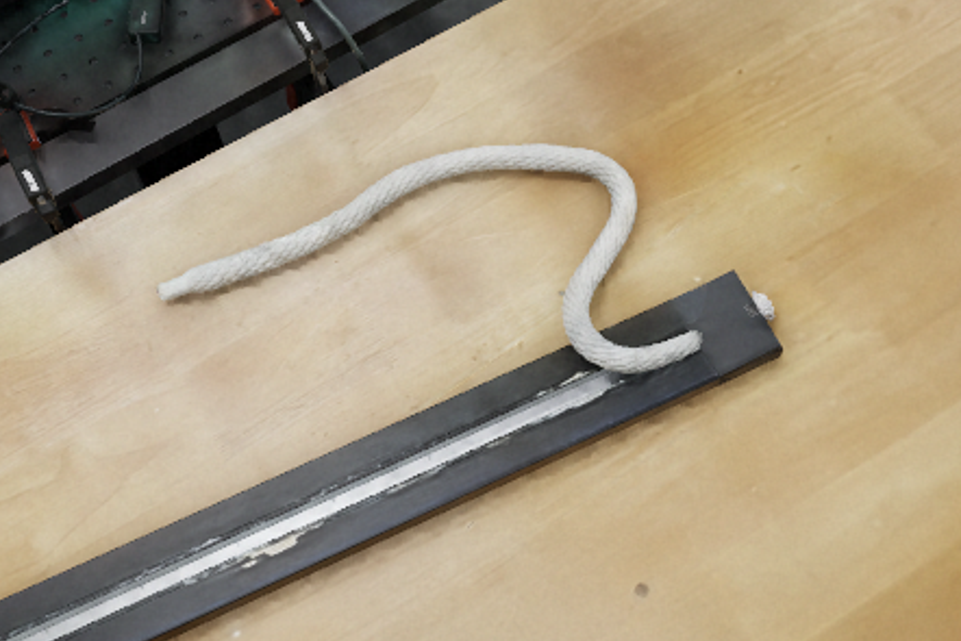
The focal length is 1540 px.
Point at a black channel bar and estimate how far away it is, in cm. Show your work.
Location: (140, 611)
Edge pixels: (276, 476), (319, 569)
Size in pixels = sqrt((319 - 276)^2 + (569 - 476)^2) = 102 px
True size: about 6.9 cm
Distance = focal length * true size / size in pixels = 1540 * 6.9 / 102 = 104.2 cm
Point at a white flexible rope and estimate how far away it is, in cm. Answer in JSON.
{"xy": [616, 240], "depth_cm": 108.4}
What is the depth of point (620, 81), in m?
1.161
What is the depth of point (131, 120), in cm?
114.3
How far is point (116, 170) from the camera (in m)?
1.136
